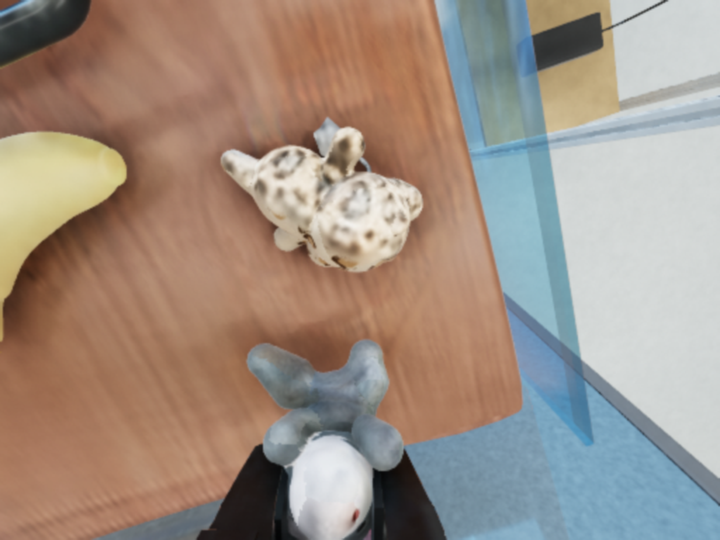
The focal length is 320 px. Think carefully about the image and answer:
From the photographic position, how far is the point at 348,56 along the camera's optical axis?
115 millimetres

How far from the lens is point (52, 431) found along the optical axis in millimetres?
149

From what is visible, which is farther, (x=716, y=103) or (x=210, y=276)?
(x=716, y=103)

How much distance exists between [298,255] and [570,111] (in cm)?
74.6

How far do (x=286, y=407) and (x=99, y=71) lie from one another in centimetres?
13.4

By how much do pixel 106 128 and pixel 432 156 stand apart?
0.397 feet

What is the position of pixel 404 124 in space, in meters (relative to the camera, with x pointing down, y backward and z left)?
(-0.055, -0.122, -0.017)

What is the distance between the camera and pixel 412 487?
0.09 metres

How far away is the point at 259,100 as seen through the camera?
11.7 cm

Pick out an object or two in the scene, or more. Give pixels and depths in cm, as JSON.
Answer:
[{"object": "spotted leopard plush", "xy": [324, 197], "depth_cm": 10.4}, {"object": "grey plush toy", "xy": [335, 408], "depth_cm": 10.8}]

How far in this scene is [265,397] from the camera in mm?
150

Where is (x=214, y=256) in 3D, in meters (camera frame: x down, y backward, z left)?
(-0.005, -0.131, 0.060)

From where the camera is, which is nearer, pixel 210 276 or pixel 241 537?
pixel 241 537

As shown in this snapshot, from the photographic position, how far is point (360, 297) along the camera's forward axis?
140 millimetres

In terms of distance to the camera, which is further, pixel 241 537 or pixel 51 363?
pixel 51 363

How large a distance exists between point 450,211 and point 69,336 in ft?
0.56

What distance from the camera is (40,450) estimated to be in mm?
151

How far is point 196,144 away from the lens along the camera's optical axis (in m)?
0.12
